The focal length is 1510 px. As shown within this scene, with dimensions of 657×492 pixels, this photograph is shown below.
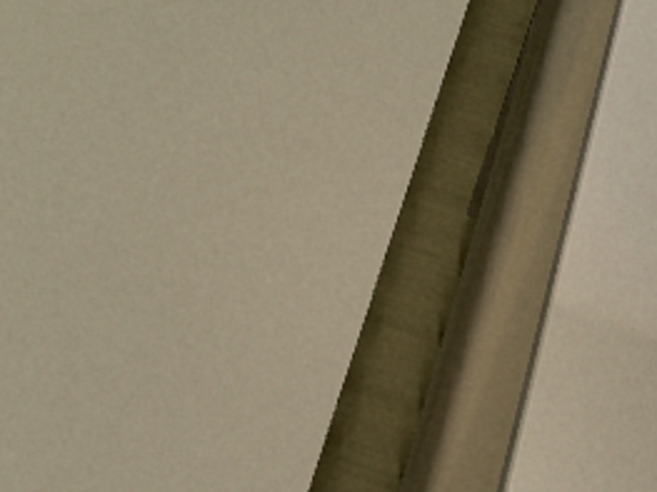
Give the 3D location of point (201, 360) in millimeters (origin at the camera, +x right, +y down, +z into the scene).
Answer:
(-68, 61, 807)

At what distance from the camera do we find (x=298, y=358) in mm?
815

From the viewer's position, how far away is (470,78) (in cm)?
197.8

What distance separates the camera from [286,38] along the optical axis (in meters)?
0.946

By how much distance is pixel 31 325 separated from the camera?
0.806 m

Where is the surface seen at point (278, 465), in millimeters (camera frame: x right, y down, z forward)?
(-26, 114, 777)

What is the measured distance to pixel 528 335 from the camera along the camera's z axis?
0.482 m

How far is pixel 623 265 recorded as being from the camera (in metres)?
0.419

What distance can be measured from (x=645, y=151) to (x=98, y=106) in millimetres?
510

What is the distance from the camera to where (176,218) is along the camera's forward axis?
0.858 meters

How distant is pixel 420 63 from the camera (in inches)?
37.36

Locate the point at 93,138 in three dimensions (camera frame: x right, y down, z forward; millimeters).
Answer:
(-136, -62, 883)

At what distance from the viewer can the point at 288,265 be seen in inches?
33.42
